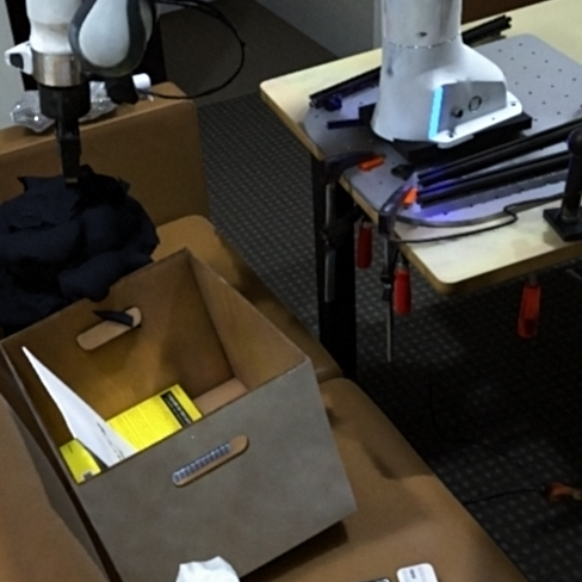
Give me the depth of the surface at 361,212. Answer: 1.61 m
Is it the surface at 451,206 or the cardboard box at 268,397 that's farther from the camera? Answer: the surface at 451,206
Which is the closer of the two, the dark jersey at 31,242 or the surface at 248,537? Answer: the surface at 248,537
